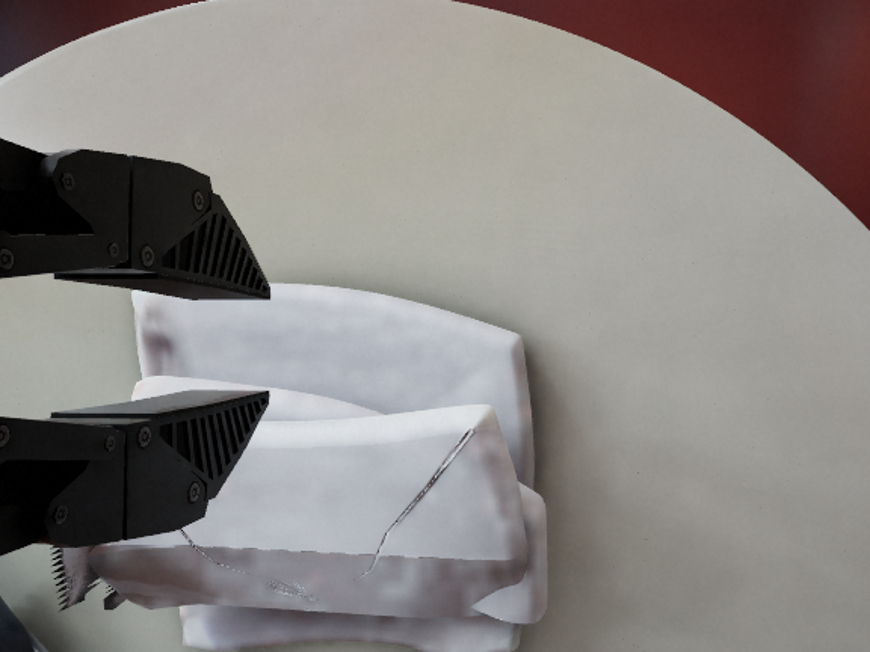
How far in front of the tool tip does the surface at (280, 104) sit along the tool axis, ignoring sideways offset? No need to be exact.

About 12 cm

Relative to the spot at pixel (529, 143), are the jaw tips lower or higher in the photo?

Lower

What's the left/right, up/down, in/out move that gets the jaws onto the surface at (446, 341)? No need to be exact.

Right: 6 cm / up: 0 cm / forward: 10 cm

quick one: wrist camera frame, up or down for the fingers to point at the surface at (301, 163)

Up

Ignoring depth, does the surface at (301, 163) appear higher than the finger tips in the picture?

Yes

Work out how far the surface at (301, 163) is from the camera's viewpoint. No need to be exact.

About 33 cm

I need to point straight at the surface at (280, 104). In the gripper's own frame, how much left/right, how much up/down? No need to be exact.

Left: 3 cm / up: 13 cm

